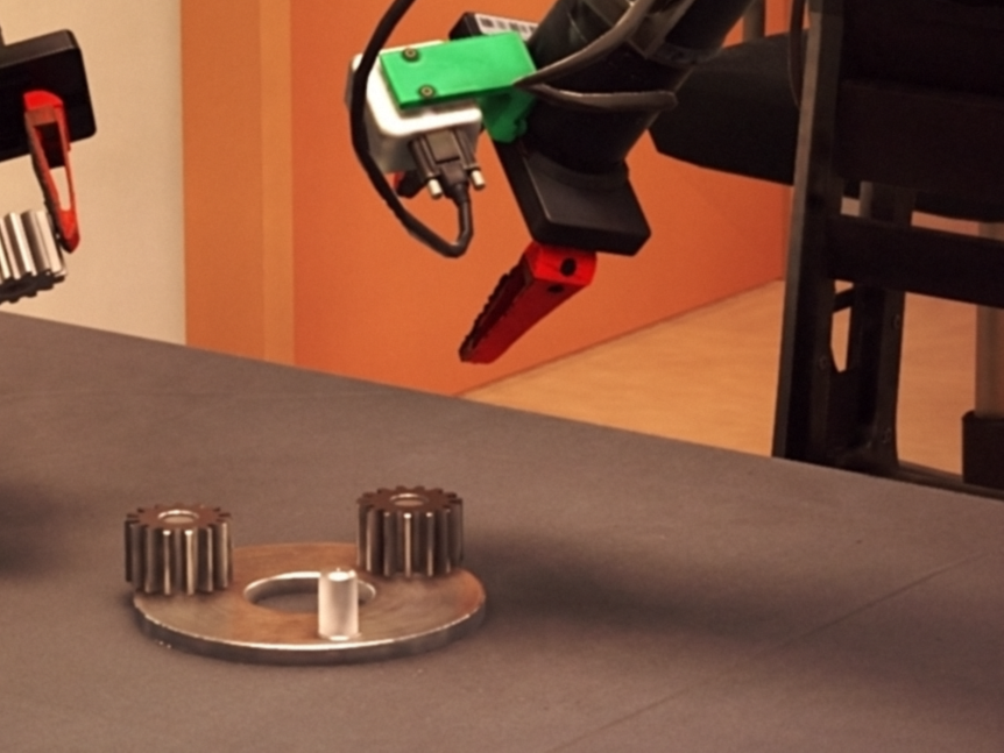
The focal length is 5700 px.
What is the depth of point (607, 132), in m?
2.148
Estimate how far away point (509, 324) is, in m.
2.183
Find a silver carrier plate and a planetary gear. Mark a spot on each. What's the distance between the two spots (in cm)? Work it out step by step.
Silver carrier plate: at (351, 637), depth ≈ 216.7 cm
Planetary gear: at (423, 533), depth ≈ 223.9 cm
Offset in the image plane ≈ 4.6 cm
Depth offset = 223.9 − 216.7 = 7.2 cm
Total distance = √(offset in the image plane² + depth offset²) = √(4.6² + 7.2²) = 8.5 cm
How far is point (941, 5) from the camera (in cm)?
269.1
